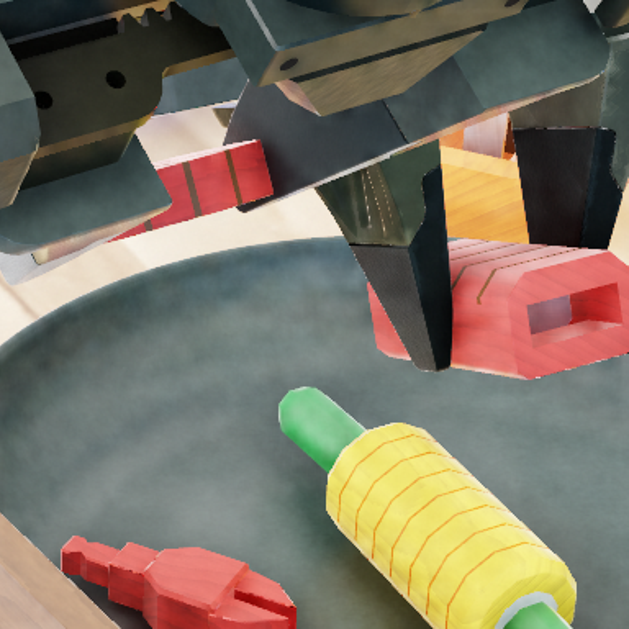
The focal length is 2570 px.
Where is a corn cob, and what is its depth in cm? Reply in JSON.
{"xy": [461, 583], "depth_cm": 57.9}
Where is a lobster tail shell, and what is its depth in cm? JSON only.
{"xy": [484, 323], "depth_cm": 59.0}
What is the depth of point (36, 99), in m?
0.361
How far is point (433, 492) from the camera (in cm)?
59.9
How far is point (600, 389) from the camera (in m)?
0.688
